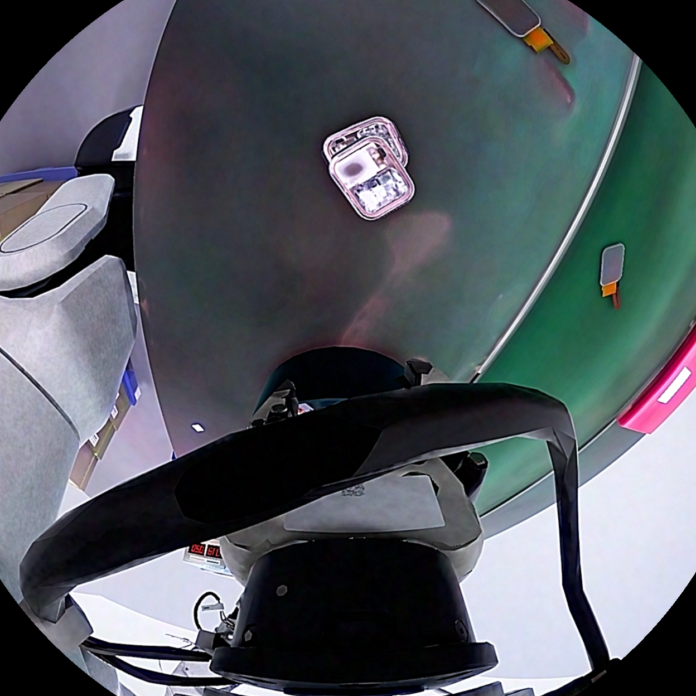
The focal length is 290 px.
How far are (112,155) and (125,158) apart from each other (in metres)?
0.050

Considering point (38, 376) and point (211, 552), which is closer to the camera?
point (38, 376)

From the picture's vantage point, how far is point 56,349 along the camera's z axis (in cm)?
15.0

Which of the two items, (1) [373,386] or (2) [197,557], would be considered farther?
(2) [197,557]

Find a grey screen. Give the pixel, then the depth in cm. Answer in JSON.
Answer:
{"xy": [614, 270], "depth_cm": 19.4}

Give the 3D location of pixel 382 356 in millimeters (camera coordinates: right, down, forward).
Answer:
(30, 7, 246)

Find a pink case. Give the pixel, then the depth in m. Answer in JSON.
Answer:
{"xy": [385, 181], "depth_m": 0.147}

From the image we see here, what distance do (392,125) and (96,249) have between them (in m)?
0.647

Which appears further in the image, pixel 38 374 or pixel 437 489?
pixel 38 374

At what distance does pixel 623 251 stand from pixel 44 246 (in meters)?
0.571

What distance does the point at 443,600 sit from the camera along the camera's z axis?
0.038 meters

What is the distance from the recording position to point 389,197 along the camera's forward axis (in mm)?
153

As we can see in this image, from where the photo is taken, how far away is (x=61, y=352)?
0.511 feet

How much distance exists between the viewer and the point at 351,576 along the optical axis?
0.041m

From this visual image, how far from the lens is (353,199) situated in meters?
0.151

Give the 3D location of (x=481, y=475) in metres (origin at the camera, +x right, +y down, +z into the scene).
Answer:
(0.049, 0.047, 0.090)

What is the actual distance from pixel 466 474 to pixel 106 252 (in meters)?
0.736

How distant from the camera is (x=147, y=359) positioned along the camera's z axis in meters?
1.340

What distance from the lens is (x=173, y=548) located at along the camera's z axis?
0.040 ft
